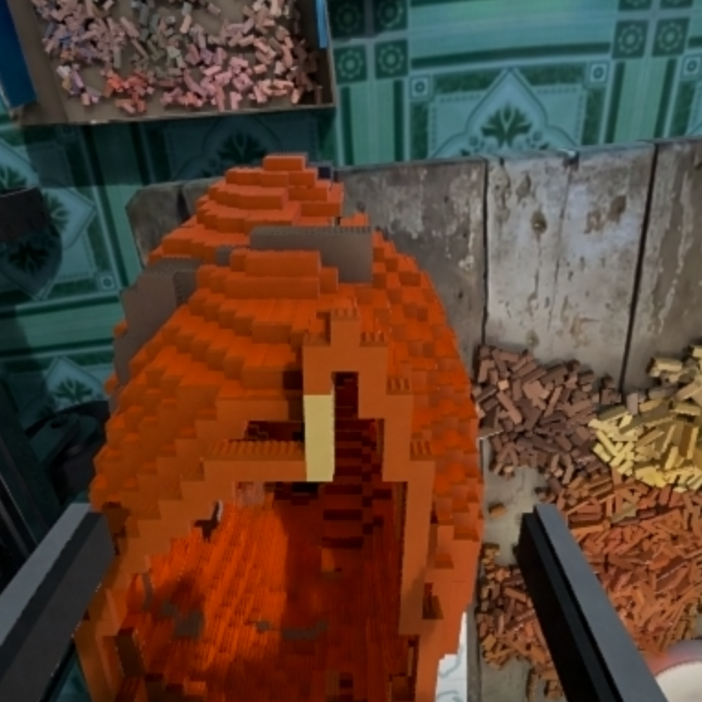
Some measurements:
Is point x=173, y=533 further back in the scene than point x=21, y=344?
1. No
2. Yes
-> 1
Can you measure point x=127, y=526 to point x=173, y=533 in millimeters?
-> 14 mm
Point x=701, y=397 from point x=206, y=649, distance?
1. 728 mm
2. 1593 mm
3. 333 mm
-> 3
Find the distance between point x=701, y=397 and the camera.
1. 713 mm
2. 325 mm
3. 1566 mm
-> 2
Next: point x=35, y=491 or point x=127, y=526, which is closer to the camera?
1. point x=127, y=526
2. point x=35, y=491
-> 1
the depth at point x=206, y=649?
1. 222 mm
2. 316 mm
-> 1
